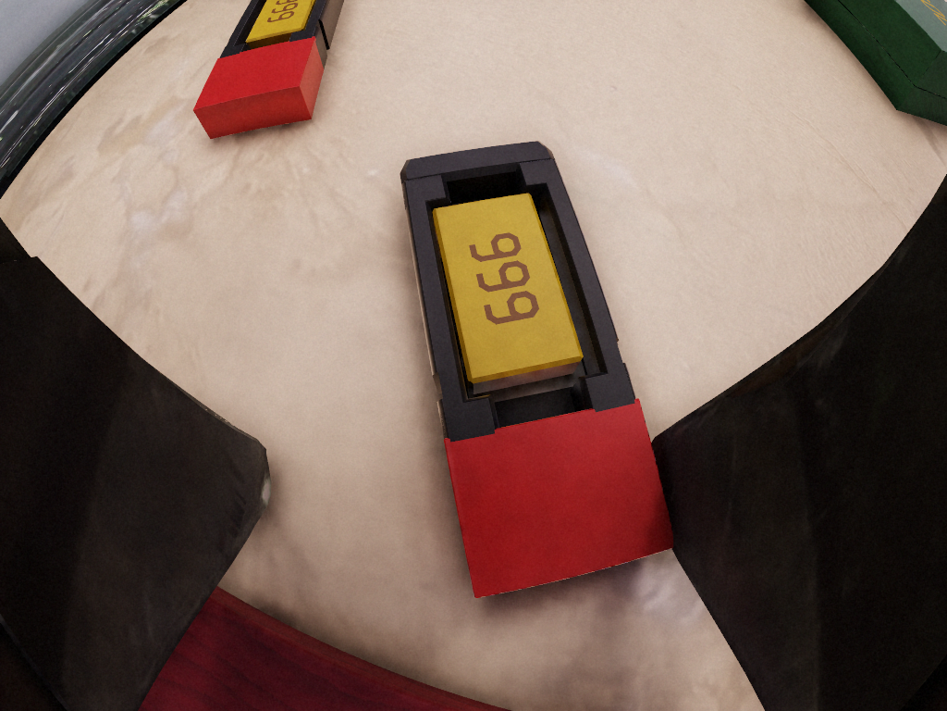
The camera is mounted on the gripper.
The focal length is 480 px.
For the fingertips to meet the rectangular container seen at (234, 94), what sideways, vertical and forward/back shift is required?
Answer:
left by 0.070 meters, up by 0.077 meters and forward by 0.056 meters
For the fingertips to meet the gold bar seen at (508, 261), what sideways, vertical and forward/back shift is required?
Answer:
right by 0.008 meters, up by 0.028 meters and forward by 0.018 meters
For the fingertips to meet the point at (870, 175), what sideways, vertical and forward/back shift is required?
Answer:
right by 0.146 meters, up by 0.063 meters and forward by 0.060 meters
For the fingertips to meet the point at (613, 118), what sideways, vertical and forward/back shift is required?
Answer:
right by 0.043 meters, up by 0.067 meters and forward by 0.065 meters
